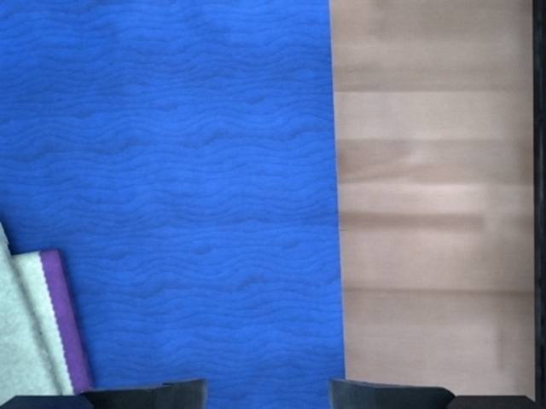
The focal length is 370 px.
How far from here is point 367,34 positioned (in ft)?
1.151

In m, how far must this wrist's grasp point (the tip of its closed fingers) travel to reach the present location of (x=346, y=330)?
0.169

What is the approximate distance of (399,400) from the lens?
127 mm

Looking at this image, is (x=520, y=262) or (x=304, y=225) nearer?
(x=304, y=225)

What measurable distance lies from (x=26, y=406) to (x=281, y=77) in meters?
0.234

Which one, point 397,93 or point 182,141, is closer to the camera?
point 182,141

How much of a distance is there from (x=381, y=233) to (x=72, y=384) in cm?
27.8

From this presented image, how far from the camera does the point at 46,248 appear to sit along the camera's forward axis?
0.274 meters

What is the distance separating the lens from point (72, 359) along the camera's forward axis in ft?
0.876

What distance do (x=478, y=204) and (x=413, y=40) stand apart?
0.542ft

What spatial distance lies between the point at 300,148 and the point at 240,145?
0.145ft

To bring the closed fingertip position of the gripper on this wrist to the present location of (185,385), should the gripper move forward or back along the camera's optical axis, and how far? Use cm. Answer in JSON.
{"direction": "back", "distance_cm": 3.6}

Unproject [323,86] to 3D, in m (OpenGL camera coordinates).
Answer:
(0.037, 0.086, -0.268)

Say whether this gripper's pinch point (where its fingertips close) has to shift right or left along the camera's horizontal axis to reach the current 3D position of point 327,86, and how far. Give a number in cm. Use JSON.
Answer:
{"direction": "right", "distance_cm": 4.0}

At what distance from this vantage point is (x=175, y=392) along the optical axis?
0.148m

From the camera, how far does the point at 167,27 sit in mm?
273

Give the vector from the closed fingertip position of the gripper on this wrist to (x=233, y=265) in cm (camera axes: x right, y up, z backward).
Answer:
(-2.8, 5.2, -7.4)

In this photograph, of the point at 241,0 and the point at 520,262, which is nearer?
the point at 241,0

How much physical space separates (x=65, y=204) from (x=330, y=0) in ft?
0.971

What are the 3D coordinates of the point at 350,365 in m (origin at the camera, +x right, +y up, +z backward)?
(0.072, -0.151, -0.346)

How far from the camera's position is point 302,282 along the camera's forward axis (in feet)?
0.874

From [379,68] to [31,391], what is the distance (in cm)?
38.8

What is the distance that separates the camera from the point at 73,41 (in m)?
0.276

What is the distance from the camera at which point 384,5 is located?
0.351m

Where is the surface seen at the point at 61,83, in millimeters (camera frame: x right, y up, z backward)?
(-157, 90, -276)
